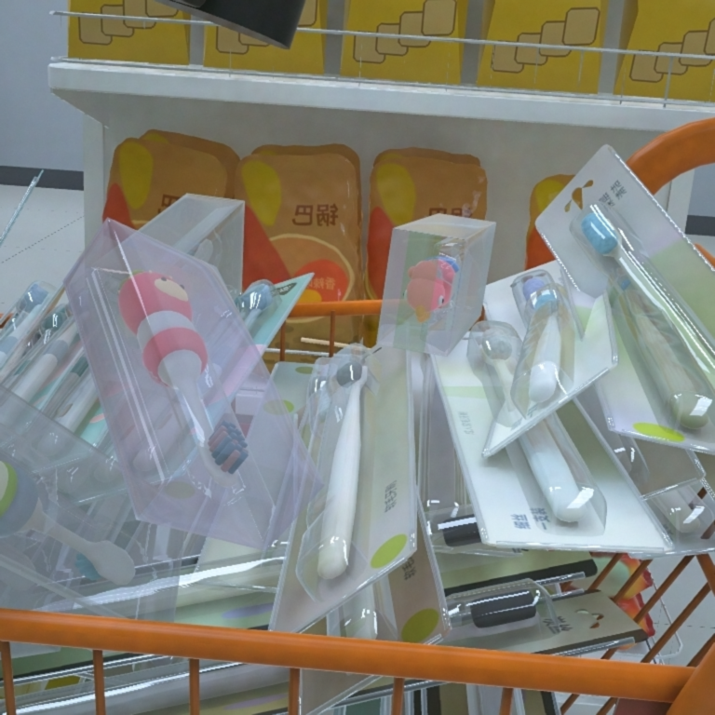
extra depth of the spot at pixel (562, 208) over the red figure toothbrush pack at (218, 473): 22 cm
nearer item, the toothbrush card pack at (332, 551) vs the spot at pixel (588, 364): the toothbrush card pack at (332, 551)
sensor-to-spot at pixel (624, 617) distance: 36 cm
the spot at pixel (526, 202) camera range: 155 cm
